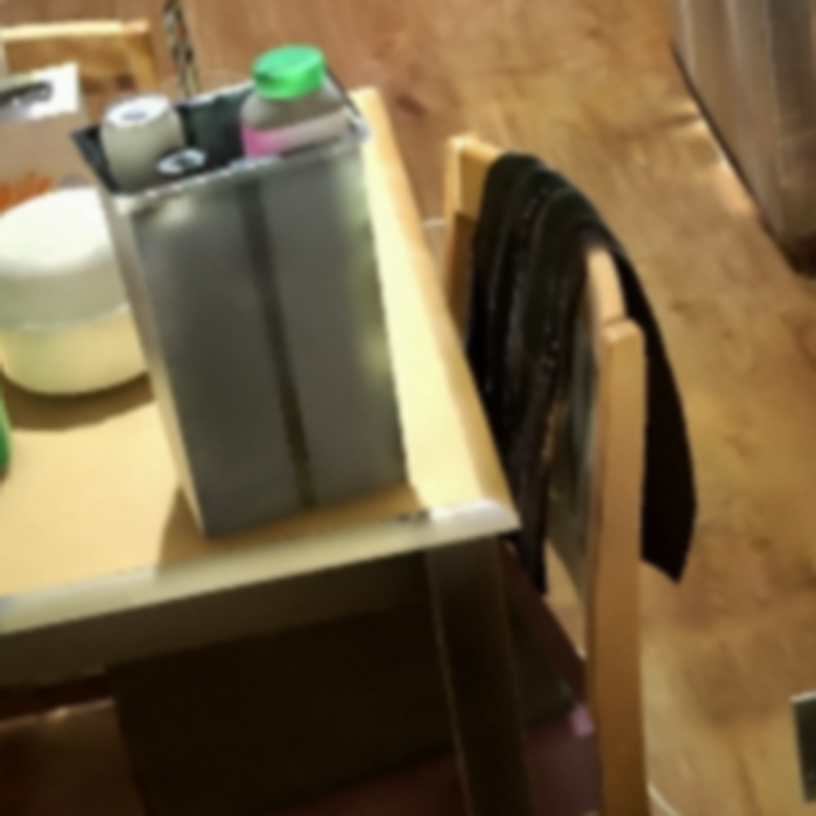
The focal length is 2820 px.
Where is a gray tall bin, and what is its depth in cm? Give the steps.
Location: (253, 379)
Edges: (209, 94), (333, 503)
Size in pixels = √((333 − 209)² + (503 − 94)²) = 427 px
True size ≈ 37.5 cm
Distance from the camera = focal length × true size / size in pixels = 2820 × 37.5 / 427 = 247.7 cm
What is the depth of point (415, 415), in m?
2.592
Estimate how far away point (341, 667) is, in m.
2.769
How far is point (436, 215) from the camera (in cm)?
457.8
